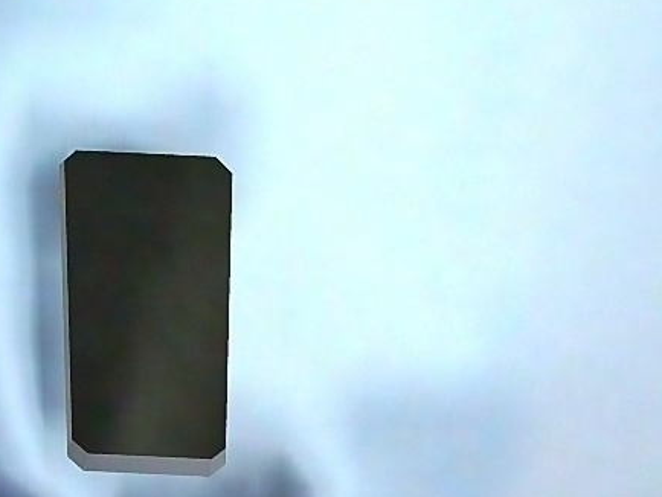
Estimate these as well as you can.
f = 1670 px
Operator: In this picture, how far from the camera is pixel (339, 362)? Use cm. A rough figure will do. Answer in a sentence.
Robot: Seen from the camera, pixel (339, 362) lies at a depth of 10 centimetres.
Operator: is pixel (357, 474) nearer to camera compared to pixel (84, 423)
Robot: yep
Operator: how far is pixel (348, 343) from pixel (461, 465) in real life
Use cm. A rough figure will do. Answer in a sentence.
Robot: A string stretched from pixel (461, 465) to pixel (348, 343) would measure 1 centimetre.
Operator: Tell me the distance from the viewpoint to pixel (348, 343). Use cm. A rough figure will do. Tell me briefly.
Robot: The depth at pixel (348, 343) is 10 centimetres.
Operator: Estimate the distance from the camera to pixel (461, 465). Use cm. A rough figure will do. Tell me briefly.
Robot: Pixel (461, 465) sits 10 centimetres from the camera.
